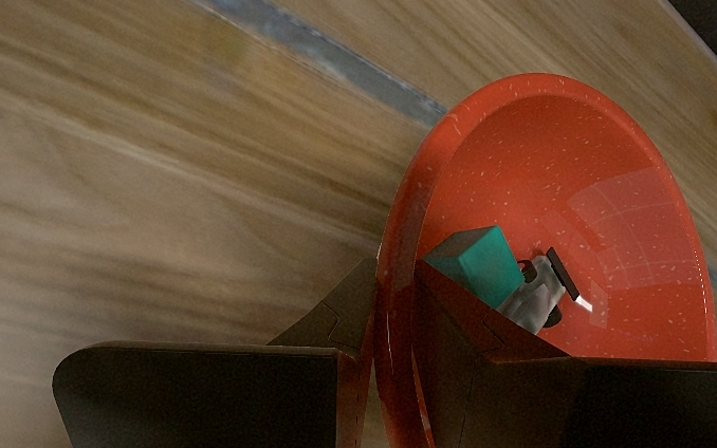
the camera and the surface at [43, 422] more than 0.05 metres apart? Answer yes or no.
yes

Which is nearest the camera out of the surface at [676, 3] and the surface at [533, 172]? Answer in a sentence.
Of the two, the surface at [676, 3] and the surface at [533, 172], the one nearest the camera is the surface at [533, 172].

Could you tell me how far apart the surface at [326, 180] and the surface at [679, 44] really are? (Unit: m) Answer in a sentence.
The 3D distance between the surface at [326, 180] and the surface at [679, 44] comes to 0.415 metres.

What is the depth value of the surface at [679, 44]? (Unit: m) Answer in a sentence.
Looking through the camera, the surface at [679, 44] is about 0.374 metres away.

